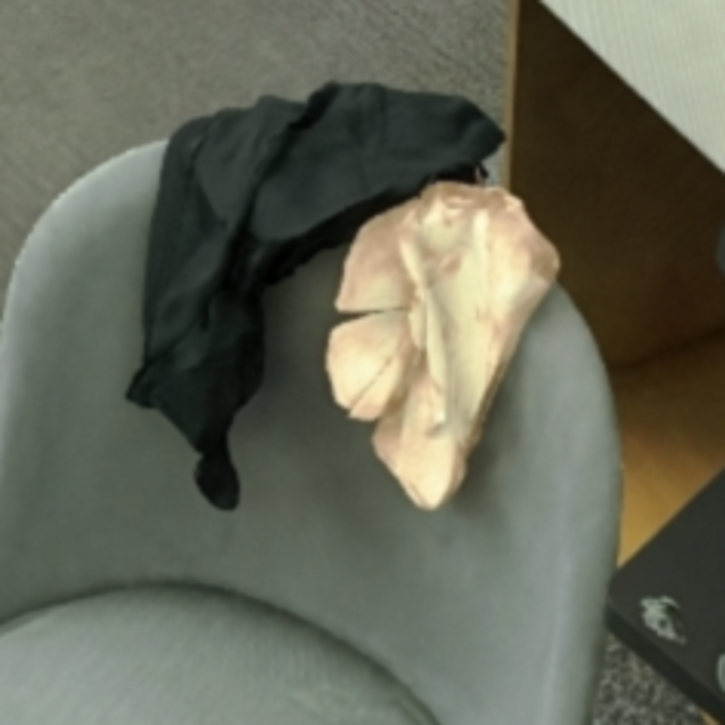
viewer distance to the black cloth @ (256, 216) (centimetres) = 107.6
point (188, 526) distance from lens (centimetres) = 129.8
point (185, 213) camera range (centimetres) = 112.4
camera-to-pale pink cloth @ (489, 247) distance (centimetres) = 104.2
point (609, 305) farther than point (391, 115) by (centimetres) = 83.6
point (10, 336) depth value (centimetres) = 120.0
